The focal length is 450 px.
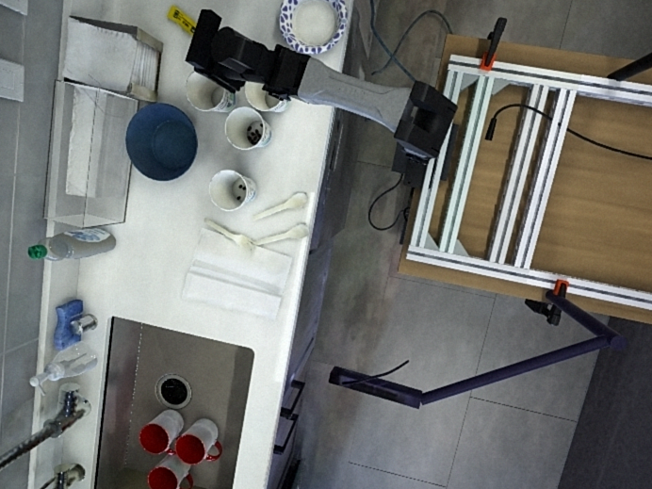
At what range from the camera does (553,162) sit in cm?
105.9

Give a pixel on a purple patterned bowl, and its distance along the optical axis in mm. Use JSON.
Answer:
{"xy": [323, 22], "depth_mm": 1010}

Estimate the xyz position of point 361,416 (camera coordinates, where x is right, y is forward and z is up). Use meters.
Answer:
(0.164, 2.039, -0.796)

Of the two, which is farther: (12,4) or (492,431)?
(492,431)

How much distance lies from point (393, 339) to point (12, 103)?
1.57 metres

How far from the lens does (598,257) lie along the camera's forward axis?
110.3 centimetres

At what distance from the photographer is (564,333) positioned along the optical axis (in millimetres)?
1852

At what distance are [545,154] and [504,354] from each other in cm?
111.7

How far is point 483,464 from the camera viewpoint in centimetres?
198.1

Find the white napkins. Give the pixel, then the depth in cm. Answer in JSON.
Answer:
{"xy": [223, 277], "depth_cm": 112.8}

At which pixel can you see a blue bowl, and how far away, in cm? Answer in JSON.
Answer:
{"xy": [166, 134], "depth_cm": 109.9}

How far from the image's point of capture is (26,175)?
983mm

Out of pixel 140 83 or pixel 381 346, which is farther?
pixel 381 346

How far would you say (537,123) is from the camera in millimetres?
1054

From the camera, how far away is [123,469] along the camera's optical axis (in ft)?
4.70

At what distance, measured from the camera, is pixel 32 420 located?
115.0cm

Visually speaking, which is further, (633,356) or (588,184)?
(633,356)

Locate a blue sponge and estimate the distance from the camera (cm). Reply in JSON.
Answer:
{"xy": [72, 308], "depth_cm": 115.9}

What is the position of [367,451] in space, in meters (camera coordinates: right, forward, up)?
(0.197, 2.057, -0.966)

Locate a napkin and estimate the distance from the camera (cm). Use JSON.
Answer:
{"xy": [105, 46], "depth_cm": 100.4}

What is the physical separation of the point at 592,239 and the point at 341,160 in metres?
0.71

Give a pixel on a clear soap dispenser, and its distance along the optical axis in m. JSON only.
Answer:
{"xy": [79, 350], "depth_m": 1.171}

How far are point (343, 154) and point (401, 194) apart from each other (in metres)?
0.57
